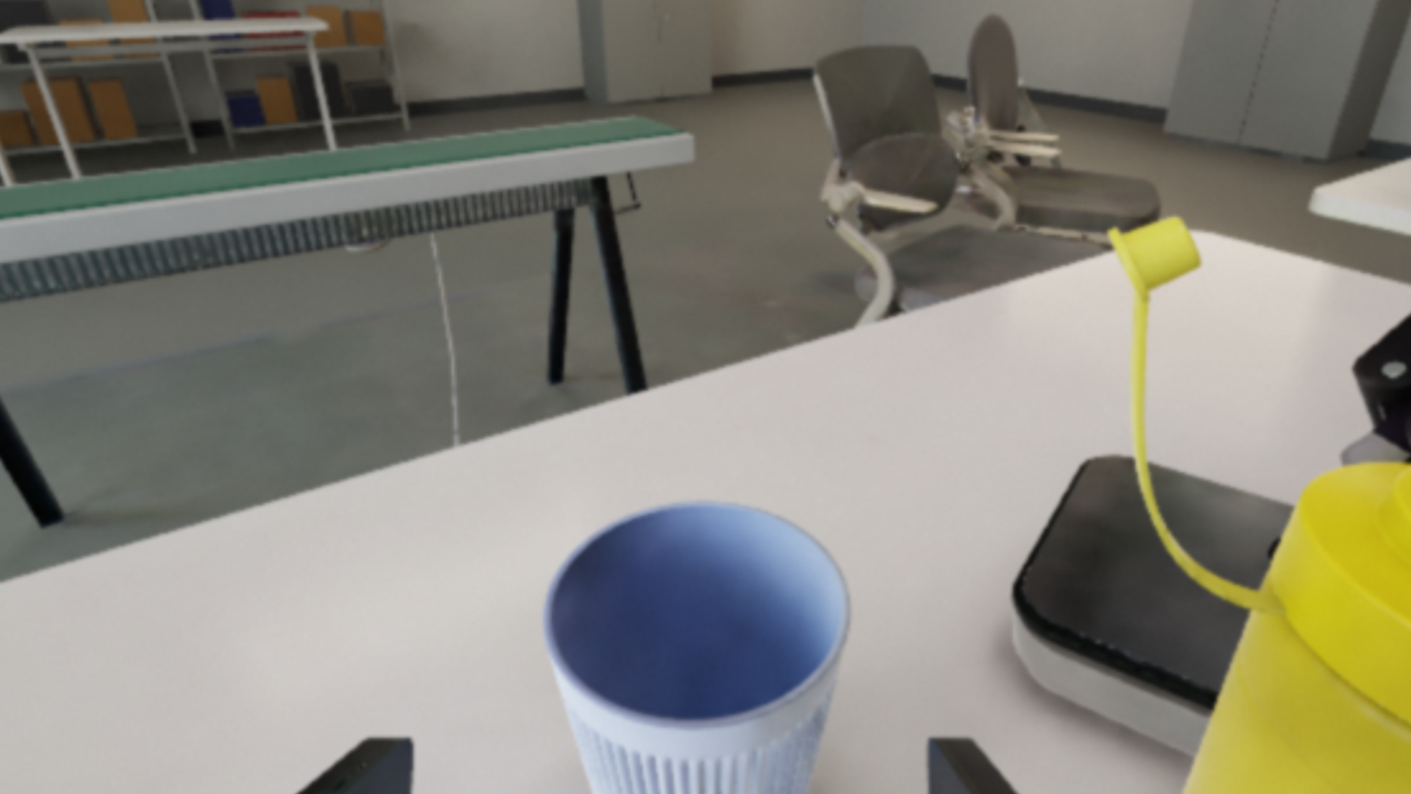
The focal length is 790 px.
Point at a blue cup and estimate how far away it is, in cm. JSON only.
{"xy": [705, 670], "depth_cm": 27.0}
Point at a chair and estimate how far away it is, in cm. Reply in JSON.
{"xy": [876, 169], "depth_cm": 153.3}
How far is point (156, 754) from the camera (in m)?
0.290
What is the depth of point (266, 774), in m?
0.282
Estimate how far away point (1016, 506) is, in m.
0.419
